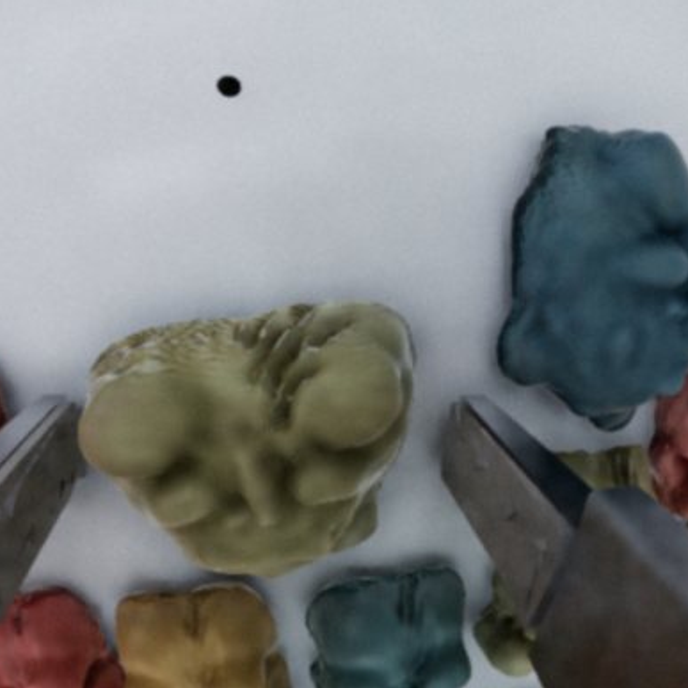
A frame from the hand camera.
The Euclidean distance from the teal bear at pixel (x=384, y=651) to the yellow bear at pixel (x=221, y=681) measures 3.1 centimeters.
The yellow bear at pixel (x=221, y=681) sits 7.7 centimeters from the camera.
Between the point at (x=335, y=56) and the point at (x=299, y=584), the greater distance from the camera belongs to the point at (x=299, y=584).
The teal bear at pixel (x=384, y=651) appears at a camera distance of 8.2 centimeters.
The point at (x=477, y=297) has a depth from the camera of 8.3 centimeters.
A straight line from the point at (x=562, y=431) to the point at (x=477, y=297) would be 3.3 centimeters long.
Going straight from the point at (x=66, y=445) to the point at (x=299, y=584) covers 5.3 centimeters.
